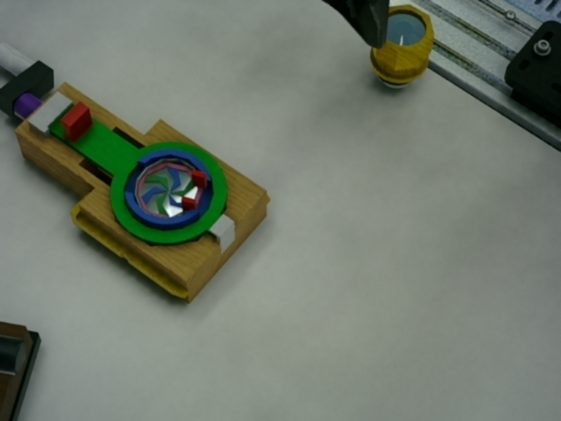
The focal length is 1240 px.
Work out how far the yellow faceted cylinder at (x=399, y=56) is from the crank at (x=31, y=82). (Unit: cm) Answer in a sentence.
A string stretched from the yellow faceted cylinder at (x=399, y=56) to the crank at (x=31, y=82) would measure 28.2 cm.

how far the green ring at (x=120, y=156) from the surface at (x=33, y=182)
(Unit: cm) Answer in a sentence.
The segment joining the green ring at (x=120, y=156) and the surface at (x=33, y=182) has a length of 8.3 cm.

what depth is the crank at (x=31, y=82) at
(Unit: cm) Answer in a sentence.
The camera sees the crank at (x=31, y=82) at a depth of 95.2 cm.

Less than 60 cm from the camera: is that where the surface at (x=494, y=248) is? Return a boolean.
false

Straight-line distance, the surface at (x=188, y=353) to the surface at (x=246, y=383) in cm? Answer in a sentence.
The distance from the surface at (x=188, y=353) to the surface at (x=246, y=383) is 4.7 cm.

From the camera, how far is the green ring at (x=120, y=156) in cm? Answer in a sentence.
The range from the camera to the green ring at (x=120, y=156) is 90.4 cm.

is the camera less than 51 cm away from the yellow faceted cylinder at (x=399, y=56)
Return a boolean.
false

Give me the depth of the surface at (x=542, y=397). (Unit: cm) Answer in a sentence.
Looking through the camera, the surface at (x=542, y=397) is about 86.3 cm away.

